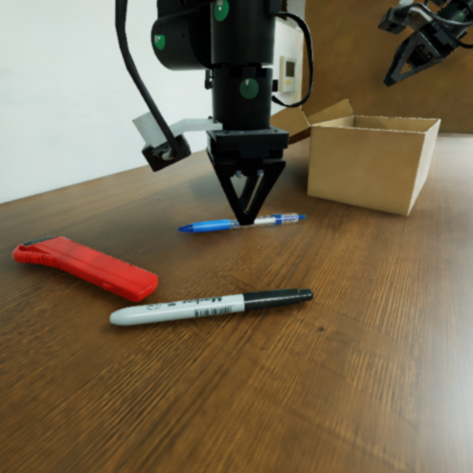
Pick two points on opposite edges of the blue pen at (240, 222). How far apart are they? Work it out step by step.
True size: about 14.5 cm
Edge pixels: (178, 229), (305, 216)
Size in the image = sqrt((305 - 178)^2 + (229 - 216)^2) = 128 px
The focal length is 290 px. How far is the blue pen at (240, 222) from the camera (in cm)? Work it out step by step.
Depth = focal length * true size / size in the image = 290 * 14.5 / 128 = 32.9 cm
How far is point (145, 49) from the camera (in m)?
0.550
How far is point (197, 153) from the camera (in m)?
0.711
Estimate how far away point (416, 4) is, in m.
0.465
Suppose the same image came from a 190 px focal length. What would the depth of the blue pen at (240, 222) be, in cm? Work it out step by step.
Depth = focal length * true size / size in the image = 190 * 14.5 / 128 = 21.5 cm
